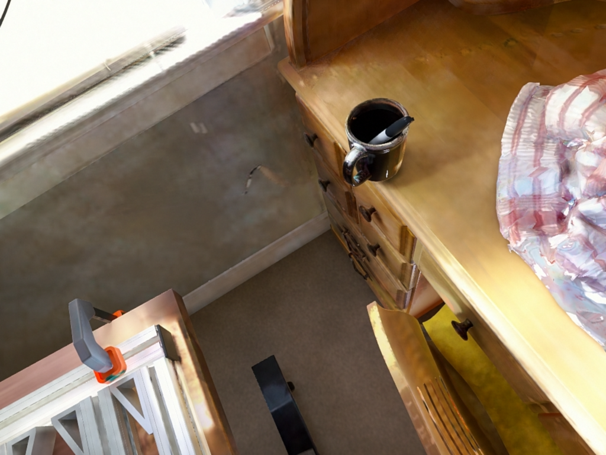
When you look at this picture and think about how far things are from the camera, which would you say is nearer, the point at (587, 170) or the point at (339, 237)? -> the point at (587, 170)
What is the depth value of the point at (491, 368)? -> 630 mm
Which one's nearer, the point at (392, 314) or the point at (464, 345)? -> the point at (392, 314)
Looking at this photo, what's the depth of the point at (560, 418)? -> 451 mm
How distant is the point at (491, 368) from the point at (587, 170)? -> 354 mm
How much distance separates the camera from the point at (570, 434)? -> 439 mm
Measure the point at (464, 345) to the point at (570, 434), straight line. -> 219 mm
